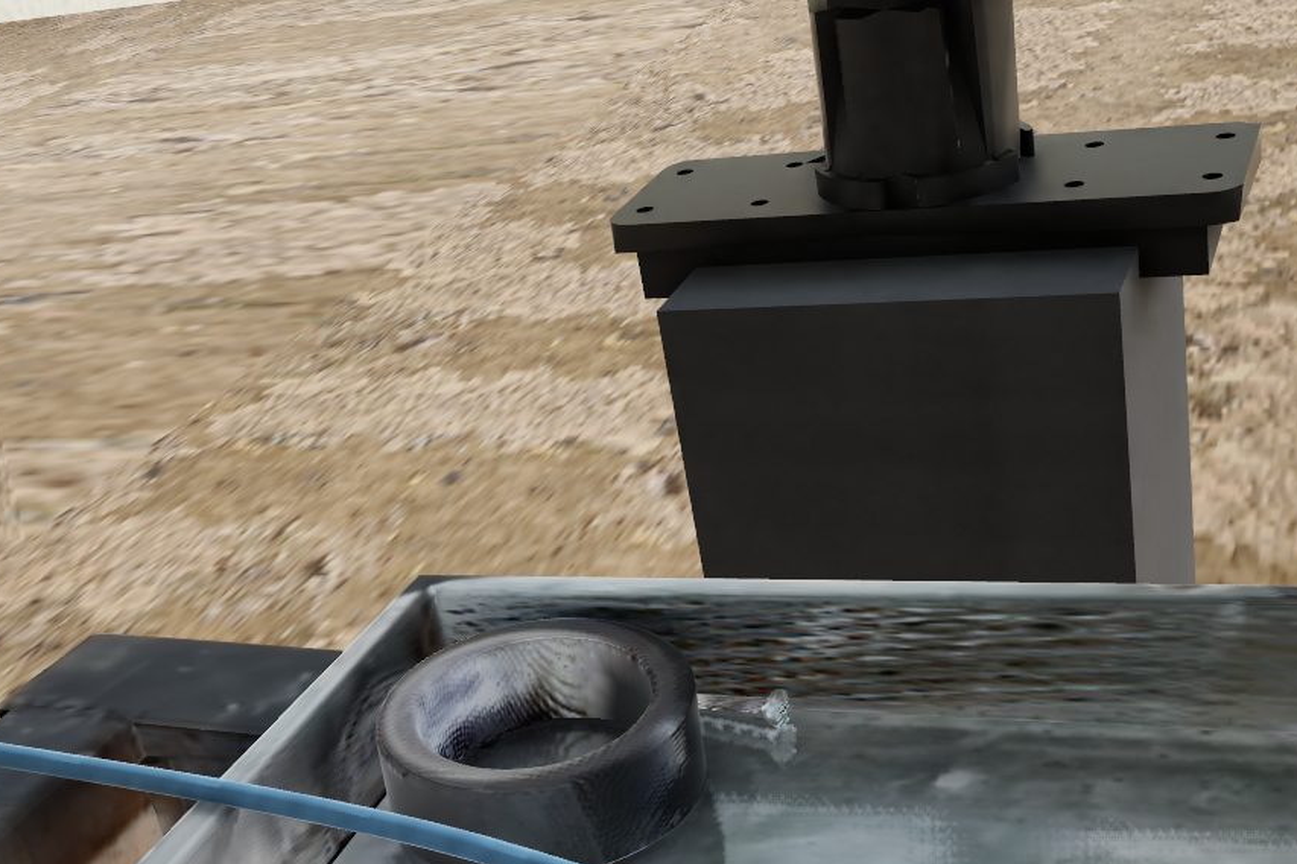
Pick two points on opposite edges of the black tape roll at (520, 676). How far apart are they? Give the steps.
Real size ≈ 6.2 cm
Edge pixels: (394, 686), (706, 772)
Size in the image = √((706 - 394)² + (772 - 686)²) = 324 px
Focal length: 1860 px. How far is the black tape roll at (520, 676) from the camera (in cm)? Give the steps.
Depth = focal length × real size / size in the image = 1860 × 6.2 / 324 = 35.6 cm
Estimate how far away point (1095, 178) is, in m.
0.56
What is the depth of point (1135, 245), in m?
0.55
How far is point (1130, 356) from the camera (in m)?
0.54
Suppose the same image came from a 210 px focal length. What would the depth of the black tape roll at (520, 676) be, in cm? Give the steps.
Depth = focal length × real size / size in the image = 210 × 6.2 / 324 = 4.0 cm
